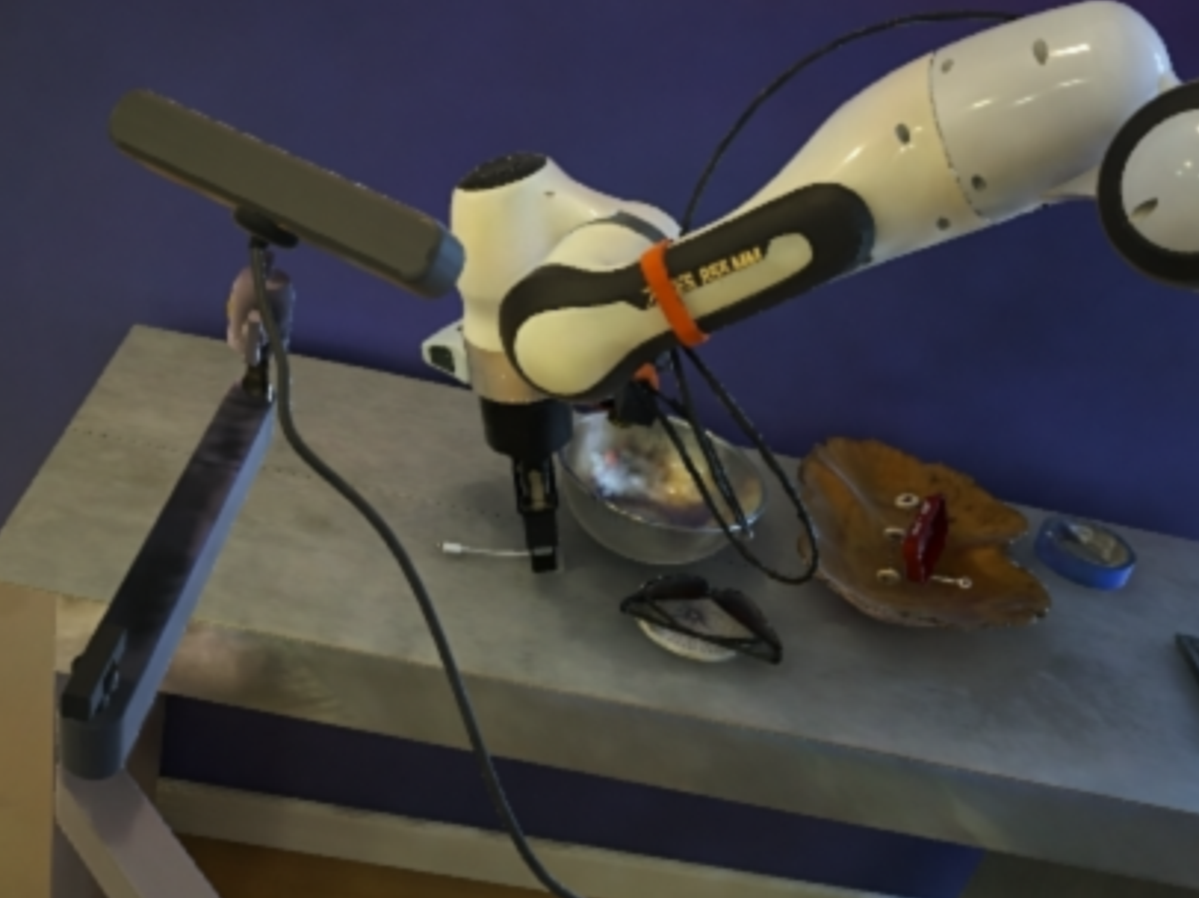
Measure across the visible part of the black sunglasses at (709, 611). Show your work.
Real size ≈ 11.8 cm
Endpoints: (641, 589), (776, 634)
Size in the image = √((776 − 641)² + (634 − 589)²) = 142 px
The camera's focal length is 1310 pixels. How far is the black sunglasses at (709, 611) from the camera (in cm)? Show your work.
Depth = focal length × real size ÷ size in the image = 1310 × 11.8 ÷ 142 = 108.9 cm
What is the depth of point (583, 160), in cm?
124.2
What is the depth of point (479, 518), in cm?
119.0
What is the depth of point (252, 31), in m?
1.184
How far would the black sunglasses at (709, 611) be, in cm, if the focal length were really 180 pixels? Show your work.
Depth = focal length × real size ÷ size in the image = 180 × 11.8 ÷ 142 = 15.0 cm
